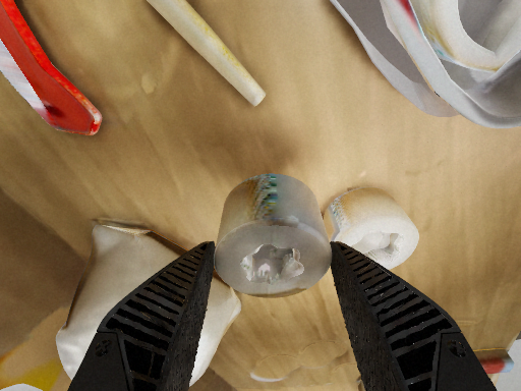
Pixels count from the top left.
What's the actual width across the off-white hollow cylinder at column 295, row 243?
1. 2 inches
2. 1 inch
1
I'm wondering how far the off-white hollow cylinder at column 295, row 243 is from the cream stick at column 234, row 71.
1. 17 inches
2. 4 inches
3. 2 inches
4. 8 inches
2
What distance is the off-white hollow cylinder at column 295, row 243 from the camera at?
1. 1 inch
2. 2 inches
3. 4 inches
4. 9 inches
3
